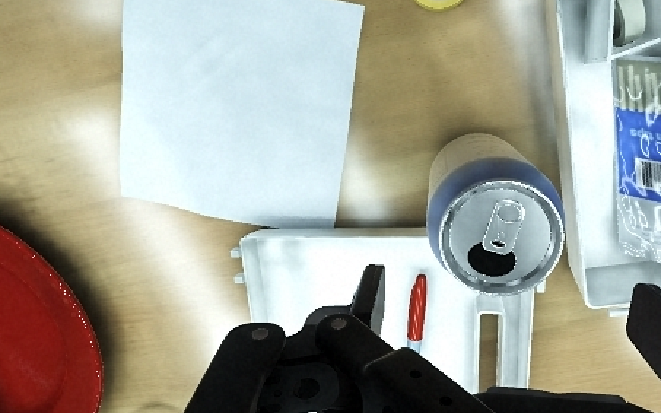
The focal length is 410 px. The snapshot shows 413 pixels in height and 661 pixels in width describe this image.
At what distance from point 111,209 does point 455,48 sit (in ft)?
0.940

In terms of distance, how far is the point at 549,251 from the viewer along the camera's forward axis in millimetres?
165

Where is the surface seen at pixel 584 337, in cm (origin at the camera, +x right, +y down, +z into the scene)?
(20.2, 10.5, 29.1)

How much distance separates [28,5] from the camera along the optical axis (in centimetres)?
32.4

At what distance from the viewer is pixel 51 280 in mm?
360

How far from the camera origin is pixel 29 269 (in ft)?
1.201

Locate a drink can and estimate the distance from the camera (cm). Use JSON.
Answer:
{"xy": [501, 232], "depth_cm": 16.6}

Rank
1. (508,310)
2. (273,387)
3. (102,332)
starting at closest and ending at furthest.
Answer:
(273,387) < (508,310) < (102,332)

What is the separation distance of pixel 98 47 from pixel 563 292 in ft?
1.247

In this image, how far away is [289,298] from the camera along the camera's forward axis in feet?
1.113

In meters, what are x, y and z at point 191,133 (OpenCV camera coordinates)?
(-0.094, -0.054, 0.320)

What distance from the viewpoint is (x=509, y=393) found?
0.085 meters

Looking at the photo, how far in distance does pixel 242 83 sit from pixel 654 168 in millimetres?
283

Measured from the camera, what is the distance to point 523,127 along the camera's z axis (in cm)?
25.8

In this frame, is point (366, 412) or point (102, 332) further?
point (102, 332)

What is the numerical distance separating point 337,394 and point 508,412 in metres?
0.043

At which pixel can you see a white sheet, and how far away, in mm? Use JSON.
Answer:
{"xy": [207, 47], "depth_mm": 297}

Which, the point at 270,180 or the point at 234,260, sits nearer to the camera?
the point at 270,180

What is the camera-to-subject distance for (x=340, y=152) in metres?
0.295
